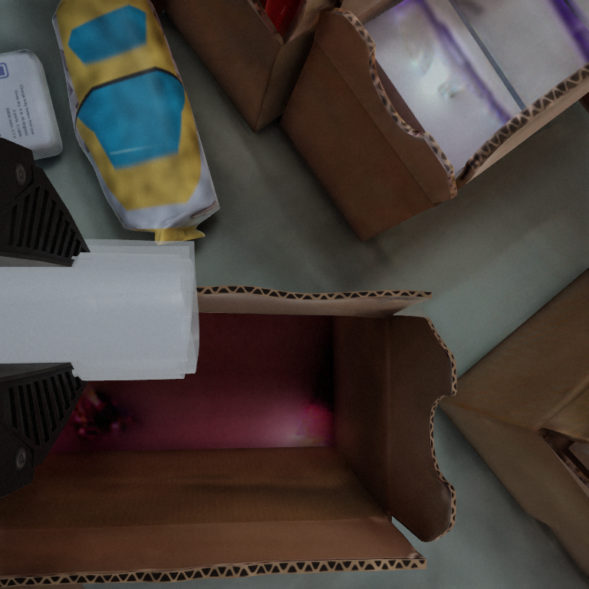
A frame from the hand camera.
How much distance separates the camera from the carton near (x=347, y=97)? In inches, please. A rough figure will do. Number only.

13

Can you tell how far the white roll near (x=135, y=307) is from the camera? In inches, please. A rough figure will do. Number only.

7

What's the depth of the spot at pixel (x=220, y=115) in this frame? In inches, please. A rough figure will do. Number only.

17

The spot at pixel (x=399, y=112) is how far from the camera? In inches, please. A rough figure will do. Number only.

13

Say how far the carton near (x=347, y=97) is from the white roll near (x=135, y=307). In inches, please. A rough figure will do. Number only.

8

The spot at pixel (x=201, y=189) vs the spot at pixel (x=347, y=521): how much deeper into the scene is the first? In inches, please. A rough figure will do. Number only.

3

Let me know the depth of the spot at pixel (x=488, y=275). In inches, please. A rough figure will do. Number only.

18

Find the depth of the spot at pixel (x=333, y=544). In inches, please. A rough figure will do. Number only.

11

